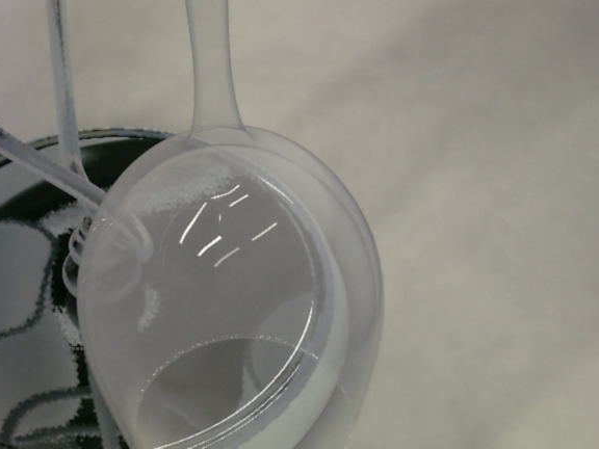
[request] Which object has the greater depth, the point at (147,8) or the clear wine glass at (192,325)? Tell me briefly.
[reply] The point at (147,8), it's more distant.
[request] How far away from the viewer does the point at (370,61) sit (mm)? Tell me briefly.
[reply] 704 millimetres from the camera.
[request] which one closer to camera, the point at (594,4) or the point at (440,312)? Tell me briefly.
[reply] The point at (440,312) is nearer the lens.
